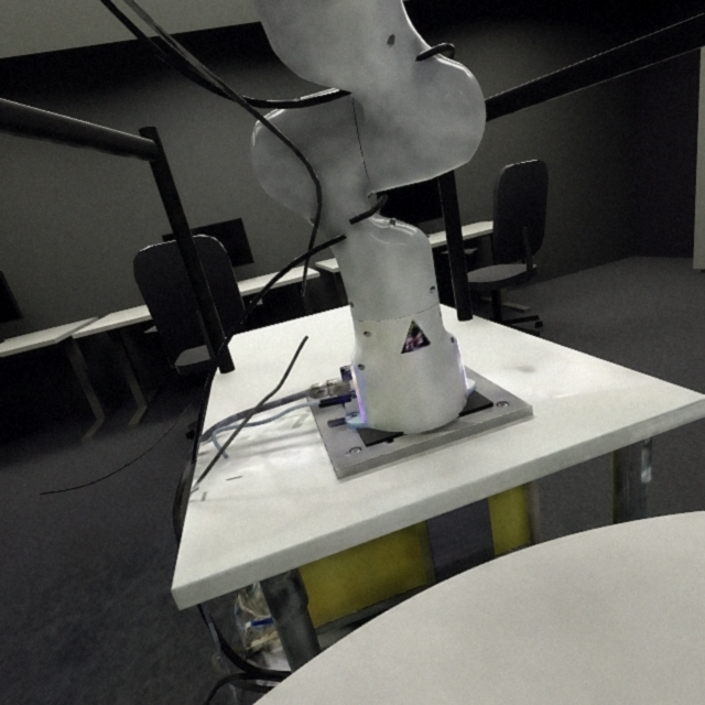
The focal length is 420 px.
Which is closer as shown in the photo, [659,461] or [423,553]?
[423,553]

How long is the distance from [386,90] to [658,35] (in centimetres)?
46.7

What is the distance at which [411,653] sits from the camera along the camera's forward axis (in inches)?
11.99

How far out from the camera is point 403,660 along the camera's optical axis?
30.1cm

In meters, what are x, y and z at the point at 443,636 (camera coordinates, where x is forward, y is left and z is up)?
(0.312, -0.068, -0.213)

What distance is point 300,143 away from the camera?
418mm

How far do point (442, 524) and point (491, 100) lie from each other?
69.5 centimetres

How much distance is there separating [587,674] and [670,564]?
0.121 metres

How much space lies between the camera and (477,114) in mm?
404

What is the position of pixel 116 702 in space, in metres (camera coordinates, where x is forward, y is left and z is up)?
(1.071, 0.609, -0.902)

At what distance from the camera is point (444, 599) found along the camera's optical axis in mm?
339

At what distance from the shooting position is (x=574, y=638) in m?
0.290

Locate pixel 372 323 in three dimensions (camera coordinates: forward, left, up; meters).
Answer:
(0.479, -0.023, 0.034)

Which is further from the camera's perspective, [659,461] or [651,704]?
[659,461]

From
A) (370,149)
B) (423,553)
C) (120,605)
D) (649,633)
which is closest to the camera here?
(649,633)

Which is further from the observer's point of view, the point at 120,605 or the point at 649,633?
the point at 120,605

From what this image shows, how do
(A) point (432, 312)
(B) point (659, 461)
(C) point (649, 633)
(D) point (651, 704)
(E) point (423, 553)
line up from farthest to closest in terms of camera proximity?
(B) point (659, 461)
(E) point (423, 553)
(A) point (432, 312)
(C) point (649, 633)
(D) point (651, 704)

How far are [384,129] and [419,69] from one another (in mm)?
54

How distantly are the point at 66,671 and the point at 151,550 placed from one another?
44.6 centimetres

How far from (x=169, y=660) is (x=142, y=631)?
168mm

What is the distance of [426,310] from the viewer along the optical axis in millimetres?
476

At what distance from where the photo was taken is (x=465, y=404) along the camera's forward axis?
1.741 ft

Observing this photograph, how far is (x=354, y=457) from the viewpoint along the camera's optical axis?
47.9 cm
